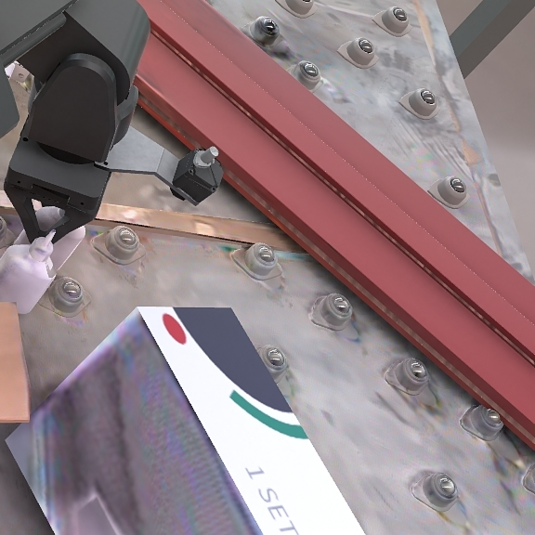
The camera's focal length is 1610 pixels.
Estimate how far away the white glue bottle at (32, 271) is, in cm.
117.1
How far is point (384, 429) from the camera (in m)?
1.27
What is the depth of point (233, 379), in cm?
102.0
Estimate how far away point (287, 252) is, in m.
1.33
